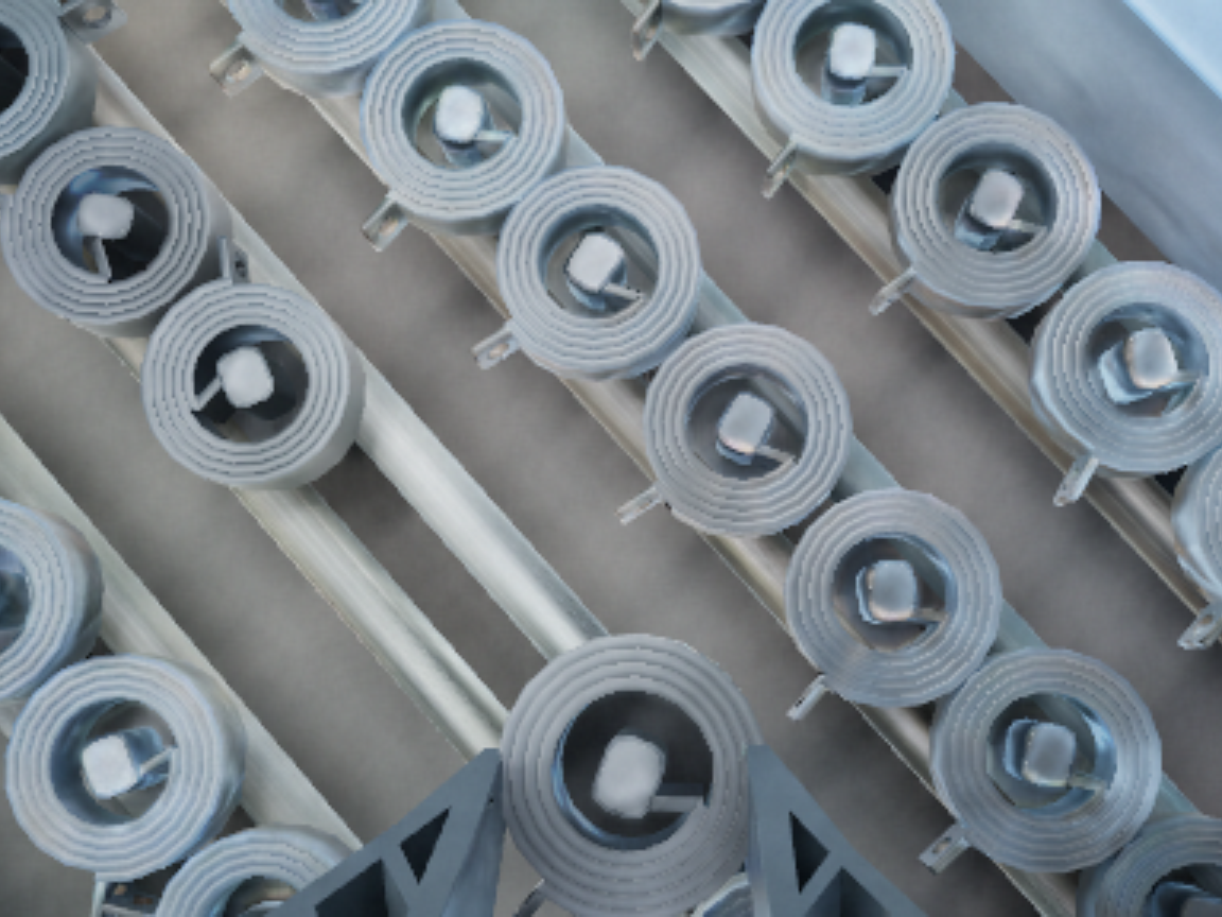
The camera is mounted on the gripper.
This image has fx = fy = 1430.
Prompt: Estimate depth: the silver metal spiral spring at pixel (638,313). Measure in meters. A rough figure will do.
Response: approx. 0.14m

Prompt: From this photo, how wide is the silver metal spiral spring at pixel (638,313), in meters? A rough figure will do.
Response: approx. 0.02m

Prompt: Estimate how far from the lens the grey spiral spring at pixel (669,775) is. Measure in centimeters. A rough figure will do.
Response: approx. 12cm

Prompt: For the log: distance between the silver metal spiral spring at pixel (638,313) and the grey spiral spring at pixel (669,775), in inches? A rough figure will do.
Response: approx. 2in

